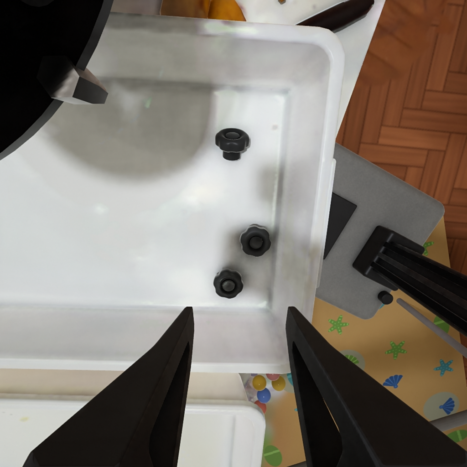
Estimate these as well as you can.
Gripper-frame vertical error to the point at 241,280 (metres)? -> The up/down move of the end effector in its own frame that lines it up with the point at 241,280 is 0.11 m down.
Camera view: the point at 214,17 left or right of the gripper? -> The point at 214,17? left.
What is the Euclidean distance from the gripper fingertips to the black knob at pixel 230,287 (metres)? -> The fingertips are 0.20 m from the black knob at pixel 230,287.
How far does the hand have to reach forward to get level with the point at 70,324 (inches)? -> 5 in along the approach axis.
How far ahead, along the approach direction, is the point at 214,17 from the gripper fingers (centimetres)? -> Estimated 25 cm.
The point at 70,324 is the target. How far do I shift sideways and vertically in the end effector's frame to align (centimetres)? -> The alignment correction needed for the point at 70,324 in gripper coordinates is 19 cm to the left and 15 cm down.
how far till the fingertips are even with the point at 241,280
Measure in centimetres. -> Something like 16 cm.
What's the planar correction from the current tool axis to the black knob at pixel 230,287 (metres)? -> Aligning the claw with the black knob at pixel 230,287 in the end effector's frame takes 0.01 m to the left and 0.12 m down.
